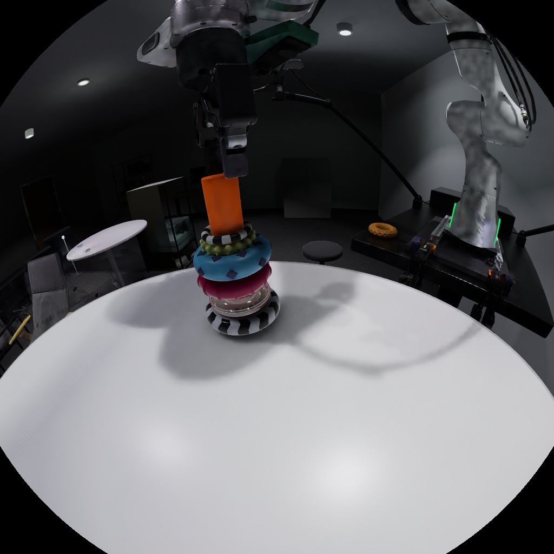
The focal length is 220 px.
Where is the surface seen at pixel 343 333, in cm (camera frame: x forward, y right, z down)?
(27.4, 8.6, 7.3)

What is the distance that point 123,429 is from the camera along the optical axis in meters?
0.158

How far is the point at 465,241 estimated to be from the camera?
432 mm

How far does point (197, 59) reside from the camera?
127 mm

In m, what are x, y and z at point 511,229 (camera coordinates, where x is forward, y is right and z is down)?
(0.620, 1.110, -0.224)

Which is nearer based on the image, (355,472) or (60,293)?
(355,472)

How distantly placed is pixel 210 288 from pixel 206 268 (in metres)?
0.028

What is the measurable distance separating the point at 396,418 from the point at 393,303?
0.189 meters

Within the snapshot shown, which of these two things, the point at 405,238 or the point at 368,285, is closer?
the point at 368,285

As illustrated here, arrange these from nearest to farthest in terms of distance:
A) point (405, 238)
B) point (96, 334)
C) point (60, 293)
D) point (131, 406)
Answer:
point (131, 406), point (96, 334), point (405, 238), point (60, 293)

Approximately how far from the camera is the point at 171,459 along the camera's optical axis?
0.141 m

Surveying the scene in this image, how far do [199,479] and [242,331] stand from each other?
17.5cm

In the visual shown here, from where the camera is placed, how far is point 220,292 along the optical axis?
242 millimetres

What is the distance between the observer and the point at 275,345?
0.871 feet

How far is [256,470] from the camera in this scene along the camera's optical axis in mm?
139

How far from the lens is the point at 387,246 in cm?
52.9

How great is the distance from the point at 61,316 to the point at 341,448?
6.253 ft
